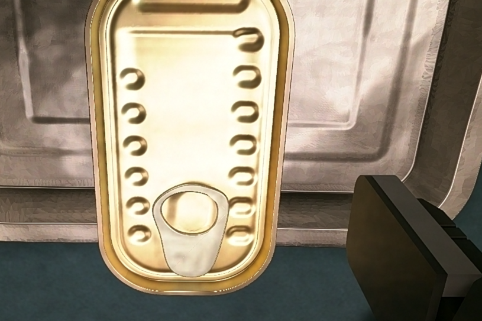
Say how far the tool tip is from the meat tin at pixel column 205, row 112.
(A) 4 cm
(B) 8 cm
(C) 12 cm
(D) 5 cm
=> A
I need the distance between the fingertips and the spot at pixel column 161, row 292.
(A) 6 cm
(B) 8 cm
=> A
